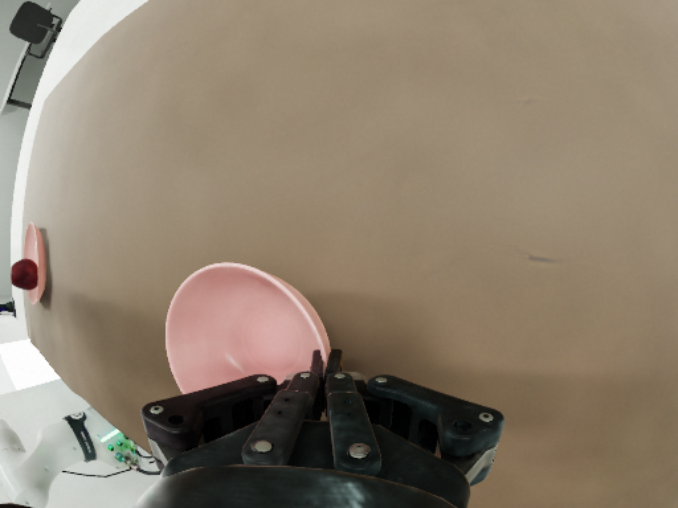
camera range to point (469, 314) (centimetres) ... 19.2
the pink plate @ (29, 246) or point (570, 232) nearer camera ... point (570, 232)
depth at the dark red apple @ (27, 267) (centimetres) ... 40.8
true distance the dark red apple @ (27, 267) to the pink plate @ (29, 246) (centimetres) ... 10.8
